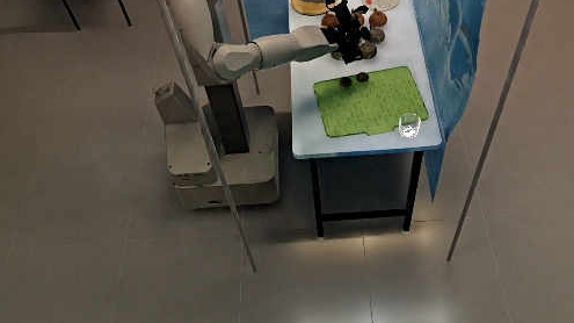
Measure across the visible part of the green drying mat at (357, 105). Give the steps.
True size ≈ 40.5 cm
Edges: (320, 113), (420, 94)
Apparent size = √((420 − 320)² + (113 − 94)²) = 102 px
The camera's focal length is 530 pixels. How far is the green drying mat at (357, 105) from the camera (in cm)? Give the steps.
Distance = focal length × true size / apparent size = 530 × 40.5 / 102 = 210.4 cm
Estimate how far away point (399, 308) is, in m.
2.38
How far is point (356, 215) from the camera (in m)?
2.46
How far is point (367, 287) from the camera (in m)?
2.44
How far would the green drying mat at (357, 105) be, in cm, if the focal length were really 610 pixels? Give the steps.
Distance = focal length × true size / apparent size = 610 × 40.5 / 102 = 242.2 cm
